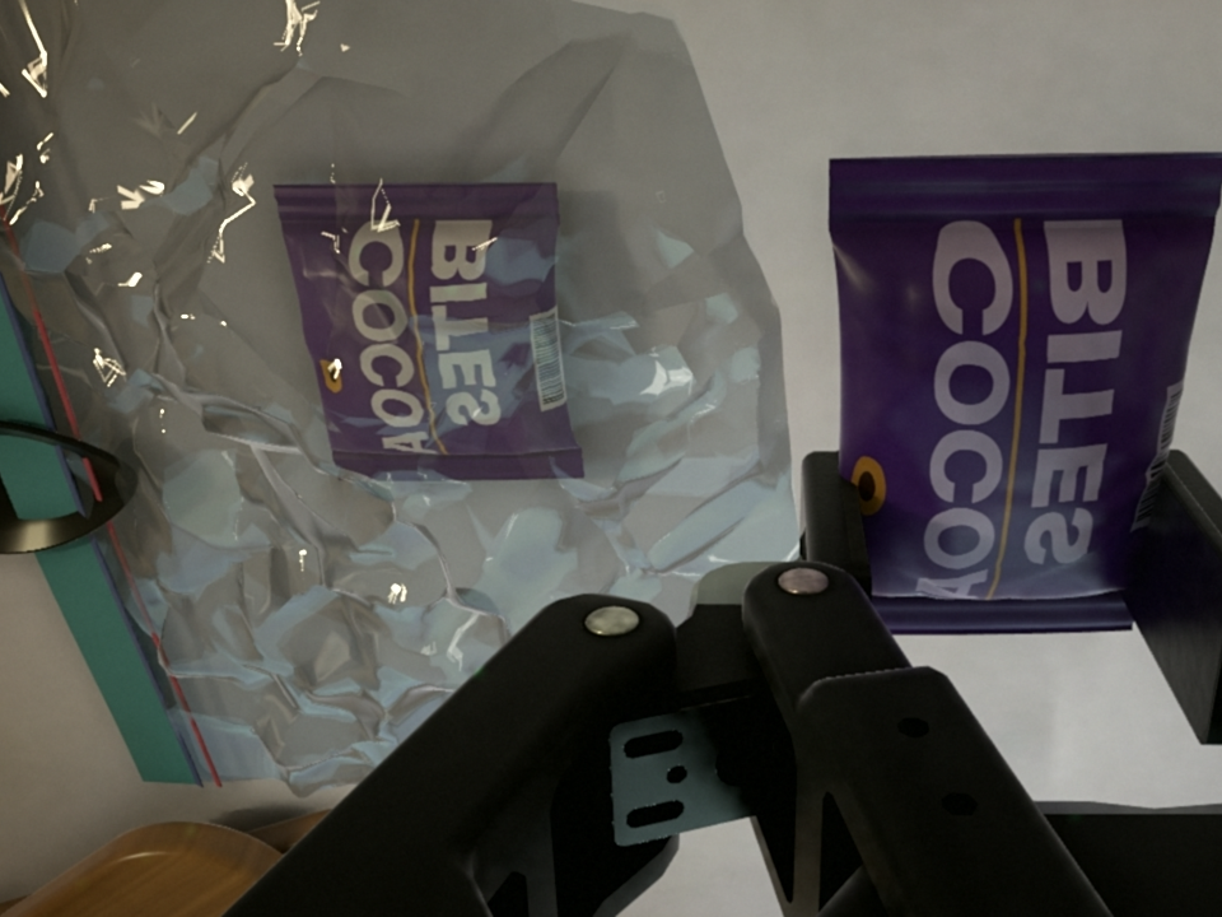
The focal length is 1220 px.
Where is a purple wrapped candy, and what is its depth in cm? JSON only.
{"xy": [954, 431], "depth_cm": 14.1}
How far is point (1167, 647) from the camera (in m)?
0.148
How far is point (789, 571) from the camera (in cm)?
12.1
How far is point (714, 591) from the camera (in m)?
0.130
